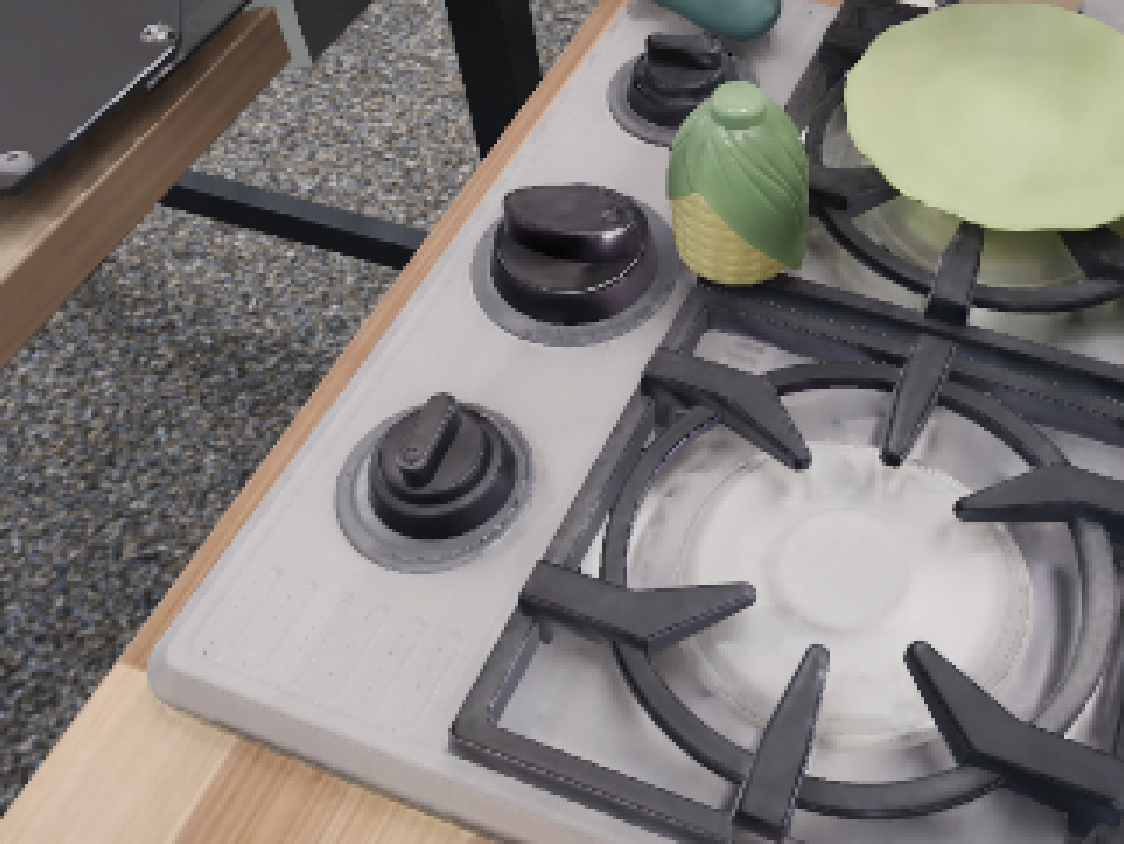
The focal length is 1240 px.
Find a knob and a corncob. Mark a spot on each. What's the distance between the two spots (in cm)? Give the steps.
Knob: at (565, 232), depth ≈ 32.8 cm
Corncob: at (761, 152), depth ≈ 30.0 cm
Gap in the image plane ≈ 5.4 cm
Depth gap = 32.8 - 30.0 = 2.8 cm
Straight-line distance = √(gap in the image plane² + depth gap²) = √(5.4² + 2.8²) = 6.1 cm
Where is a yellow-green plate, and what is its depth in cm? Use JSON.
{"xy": [971, 141], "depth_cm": 34.6}
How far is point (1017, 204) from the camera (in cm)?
32.6
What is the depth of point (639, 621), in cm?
26.2
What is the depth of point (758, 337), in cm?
33.2
